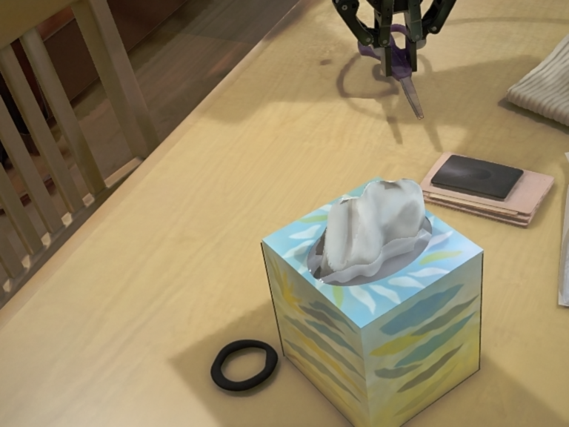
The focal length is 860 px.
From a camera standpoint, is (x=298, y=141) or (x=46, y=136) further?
(x=46, y=136)

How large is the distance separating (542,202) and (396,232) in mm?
268

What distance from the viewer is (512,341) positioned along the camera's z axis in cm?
68.6

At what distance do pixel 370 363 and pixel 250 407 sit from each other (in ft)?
0.45

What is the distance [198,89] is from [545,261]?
1.88 m

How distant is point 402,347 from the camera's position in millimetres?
585

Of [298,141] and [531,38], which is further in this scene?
[531,38]

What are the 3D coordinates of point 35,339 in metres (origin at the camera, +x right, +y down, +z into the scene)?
(-0.215, 0.109, 0.747)

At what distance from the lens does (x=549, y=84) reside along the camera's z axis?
928mm

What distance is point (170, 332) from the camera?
2.413 ft

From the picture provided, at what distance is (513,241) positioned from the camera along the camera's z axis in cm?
77.3

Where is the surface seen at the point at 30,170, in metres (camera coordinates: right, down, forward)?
(-0.337, -0.057, 1.144)

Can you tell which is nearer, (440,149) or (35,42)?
(440,149)

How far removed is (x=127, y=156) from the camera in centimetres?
229.9

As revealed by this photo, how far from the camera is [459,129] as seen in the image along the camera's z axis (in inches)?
35.88

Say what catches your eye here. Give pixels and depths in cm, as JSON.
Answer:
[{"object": "white tissue", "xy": [347, 244], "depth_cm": 58.1}, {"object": "tissue box", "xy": [422, 326], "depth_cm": 58.7}, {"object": "card wallet", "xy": [478, 194], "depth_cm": 81.2}, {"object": "black hair tie", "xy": [270, 351], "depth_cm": 69.9}]

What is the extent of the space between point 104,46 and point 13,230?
1.04m

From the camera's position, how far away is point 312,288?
581 mm
